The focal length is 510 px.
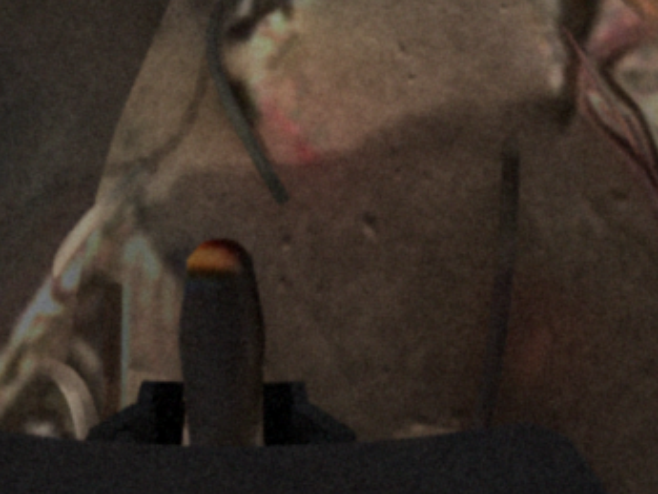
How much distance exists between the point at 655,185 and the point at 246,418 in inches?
7.76

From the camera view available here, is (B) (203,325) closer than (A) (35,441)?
No

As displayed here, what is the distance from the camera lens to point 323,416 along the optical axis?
15.5 centimetres

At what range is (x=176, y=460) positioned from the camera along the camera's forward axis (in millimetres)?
116

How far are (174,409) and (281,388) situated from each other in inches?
1.45

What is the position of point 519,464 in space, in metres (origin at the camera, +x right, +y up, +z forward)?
(0.052, -0.057, 0.123)

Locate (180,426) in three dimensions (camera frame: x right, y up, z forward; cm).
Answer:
(-4.8, -6.1, 16.0)

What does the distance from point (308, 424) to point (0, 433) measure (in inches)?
3.59

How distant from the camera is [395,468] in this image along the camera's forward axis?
12.1cm

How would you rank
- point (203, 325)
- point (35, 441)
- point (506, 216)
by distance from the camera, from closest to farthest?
point (35, 441) → point (203, 325) → point (506, 216)

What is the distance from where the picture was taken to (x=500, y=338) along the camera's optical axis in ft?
0.61

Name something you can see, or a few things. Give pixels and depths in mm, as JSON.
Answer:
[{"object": "dark tool handle", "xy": [210, 315], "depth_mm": 167}, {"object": "scrap wire", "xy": [212, 42], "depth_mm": 230}]

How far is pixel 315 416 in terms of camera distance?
15.5 cm

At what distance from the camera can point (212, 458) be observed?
11.9cm

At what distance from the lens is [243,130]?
0.21 metres

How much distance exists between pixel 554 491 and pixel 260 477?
0.07 meters

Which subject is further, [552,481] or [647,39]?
[647,39]

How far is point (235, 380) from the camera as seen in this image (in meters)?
0.17
